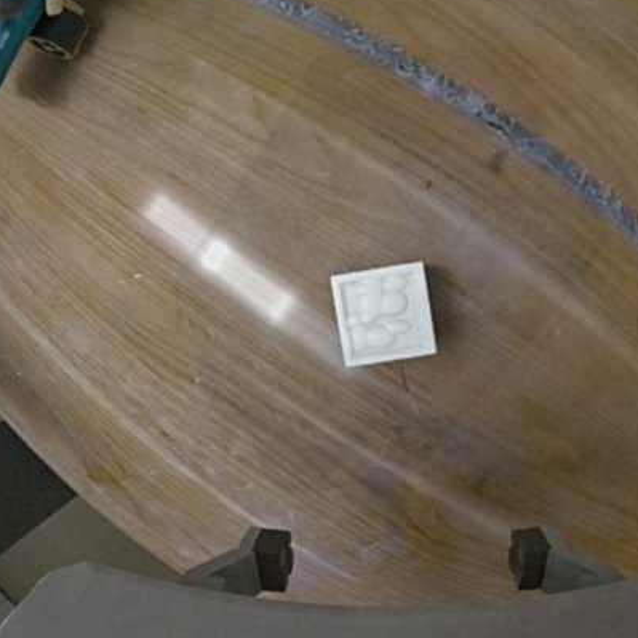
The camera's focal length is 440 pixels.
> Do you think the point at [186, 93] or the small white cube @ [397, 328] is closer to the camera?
small white cube @ [397, 328]
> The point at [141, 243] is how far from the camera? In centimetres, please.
32.6
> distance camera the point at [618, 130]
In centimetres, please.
25.7
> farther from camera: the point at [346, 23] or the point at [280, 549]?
point at [346, 23]
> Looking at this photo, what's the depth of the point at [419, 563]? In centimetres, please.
31.8
